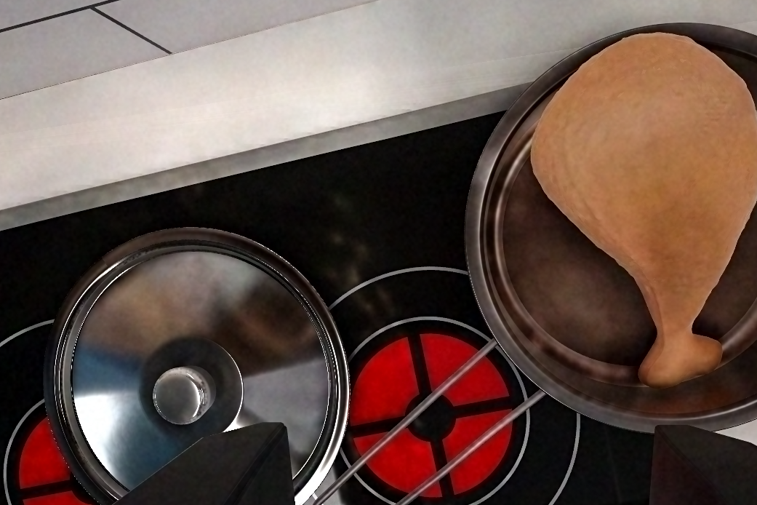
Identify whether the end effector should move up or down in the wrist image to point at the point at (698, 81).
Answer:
up
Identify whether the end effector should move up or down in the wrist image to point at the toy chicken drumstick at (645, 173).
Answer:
up
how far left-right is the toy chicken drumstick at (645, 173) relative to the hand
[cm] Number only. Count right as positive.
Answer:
3.7
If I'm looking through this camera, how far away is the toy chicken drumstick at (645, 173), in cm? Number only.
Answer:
10.8
